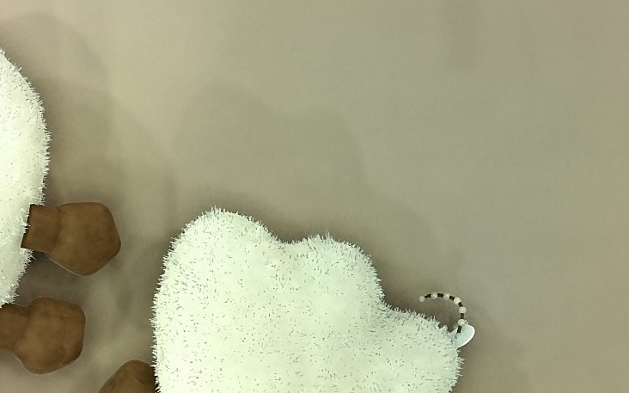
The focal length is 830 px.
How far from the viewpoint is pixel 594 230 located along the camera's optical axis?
0.221m

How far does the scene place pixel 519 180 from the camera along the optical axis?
0.219 metres

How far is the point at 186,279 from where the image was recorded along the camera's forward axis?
0.609ft

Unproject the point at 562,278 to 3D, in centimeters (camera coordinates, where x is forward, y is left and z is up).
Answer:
(22.2, -6.7, -2.2)

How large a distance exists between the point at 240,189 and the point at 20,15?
71 millimetres

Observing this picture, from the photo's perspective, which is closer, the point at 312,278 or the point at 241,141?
the point at 312,278

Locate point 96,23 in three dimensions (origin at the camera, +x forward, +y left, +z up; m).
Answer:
(0.215, 0.056, 0.044)

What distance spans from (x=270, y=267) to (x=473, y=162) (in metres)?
0.066

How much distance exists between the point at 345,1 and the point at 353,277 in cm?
7.4

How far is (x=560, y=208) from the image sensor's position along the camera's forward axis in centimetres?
22.0

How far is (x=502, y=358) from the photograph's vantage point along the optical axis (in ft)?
0.735

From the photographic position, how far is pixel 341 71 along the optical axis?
0.216 meters

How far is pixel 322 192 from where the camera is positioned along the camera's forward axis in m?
0.219

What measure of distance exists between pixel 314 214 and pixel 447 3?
0.065 metres

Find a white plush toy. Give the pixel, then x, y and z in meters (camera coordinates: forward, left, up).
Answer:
(251, 378), at (0.181, 0.014, -0.040)

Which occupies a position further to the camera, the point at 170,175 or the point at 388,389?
the point at 170,175

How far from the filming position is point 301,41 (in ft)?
0.706
